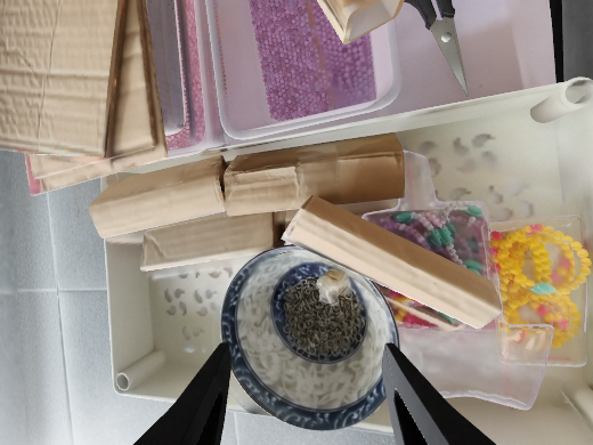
- Looking at this frame, should the TCP go left to align with the spot at (6, 33)?
- Yes
- Is the brown cardboard block at (316, 233) left or right of the gripper, and by how much? Measure in mm.
- 7mm right
- Tell me whether the spot at (55, 132) sits left of the fingers.
- Yes
- In the direction the gripper is pointing, how far off is the brown cardboard block at (316, 233)? Measure in mm.
- 61mm
- Is the spot at (55, 132) beyond where the jaws end up after a 70mm advance along their pointing direction?
- Yes
- To have my jaws aim straight at the brown cardboard block at (316, 233), which way in my camera view: up or down?
- Up
